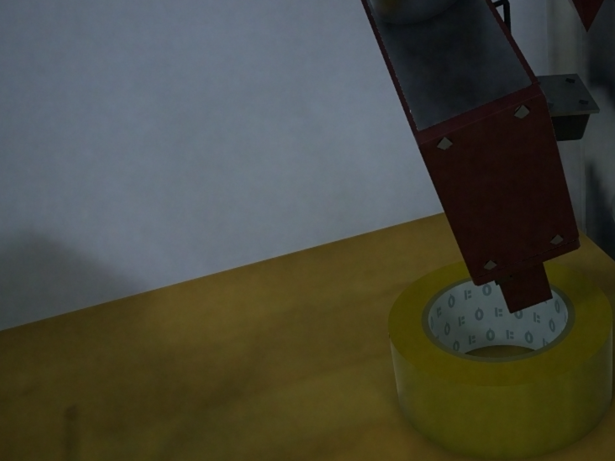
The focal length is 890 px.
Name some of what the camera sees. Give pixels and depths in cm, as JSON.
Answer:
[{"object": "yellow packing tape roll", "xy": [573, 399], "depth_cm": 45.6}]

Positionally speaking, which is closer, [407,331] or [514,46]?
[514,46]

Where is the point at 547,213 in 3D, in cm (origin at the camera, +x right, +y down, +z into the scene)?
(8.8, -0.6, 32.7)

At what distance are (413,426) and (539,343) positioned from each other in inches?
3.86

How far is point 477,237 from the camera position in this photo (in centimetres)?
32.9

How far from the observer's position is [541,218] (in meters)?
0.328

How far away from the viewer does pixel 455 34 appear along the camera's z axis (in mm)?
321

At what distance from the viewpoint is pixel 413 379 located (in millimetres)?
476

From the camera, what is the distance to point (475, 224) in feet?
1.064

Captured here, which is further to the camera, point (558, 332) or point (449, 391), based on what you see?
point (558, 332)

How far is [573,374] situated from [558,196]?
159 mm

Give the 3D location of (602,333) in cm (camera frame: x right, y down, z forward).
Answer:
(15.5, 5.4, 46.6)

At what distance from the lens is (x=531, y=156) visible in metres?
0.305

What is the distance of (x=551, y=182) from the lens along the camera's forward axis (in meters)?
0.315

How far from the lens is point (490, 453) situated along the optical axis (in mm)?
469

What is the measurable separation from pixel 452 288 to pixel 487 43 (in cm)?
23.7

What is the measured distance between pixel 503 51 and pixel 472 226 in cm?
6.3
